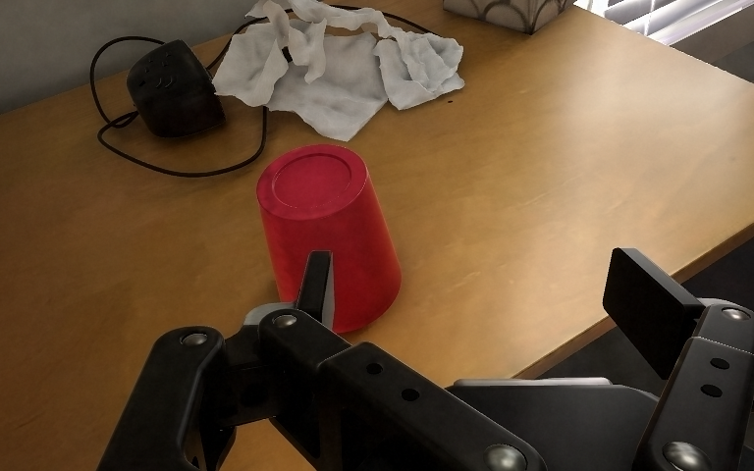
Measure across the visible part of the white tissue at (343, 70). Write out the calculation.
Actual size ≈ 17.7 cm
Endpoints: (245, 33), (425, 101)
Apparent size = √((425 - 245)² + (101 - 33)²) = 192 px
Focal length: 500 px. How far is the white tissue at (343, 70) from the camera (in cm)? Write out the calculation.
Depth = focal length × actual size / apparent size = 500 × 17.7 / 192 = 46.1 cm
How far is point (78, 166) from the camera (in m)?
0.425
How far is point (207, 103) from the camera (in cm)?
41.9
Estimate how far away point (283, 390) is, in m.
0.110
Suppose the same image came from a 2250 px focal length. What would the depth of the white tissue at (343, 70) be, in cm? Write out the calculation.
Depth = focal length × actual size / apparent size = 2250 × 17.7 / 192 = 207.4 cm
